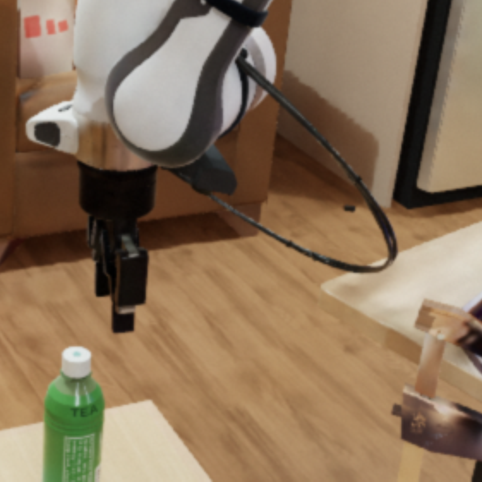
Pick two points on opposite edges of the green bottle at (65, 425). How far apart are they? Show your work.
Actual span ≈ 6.3 cm
Edge pixels: (43, 425), (102, 427)
Span in the image = √((102 - 43)² + (427 - 425)²) = 59 px
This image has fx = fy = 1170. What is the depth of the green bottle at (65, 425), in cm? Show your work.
Depth = focal length × actual span / span in the image = 1170 × 6.3 / 59 = 124.9 cm
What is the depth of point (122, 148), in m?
1.048
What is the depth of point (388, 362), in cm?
243.9
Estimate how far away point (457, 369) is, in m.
1.099
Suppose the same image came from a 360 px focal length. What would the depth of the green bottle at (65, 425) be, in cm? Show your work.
Depth = focal length × actual span / span in the image = 360 × 6.3 / 59 = 38.4 cm
